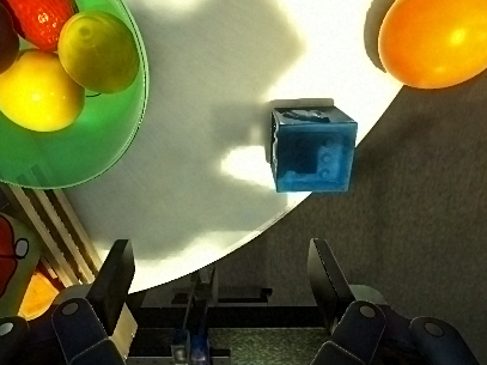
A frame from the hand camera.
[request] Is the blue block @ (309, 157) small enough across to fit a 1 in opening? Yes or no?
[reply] no
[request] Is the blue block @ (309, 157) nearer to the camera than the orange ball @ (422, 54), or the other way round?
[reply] the orange ball
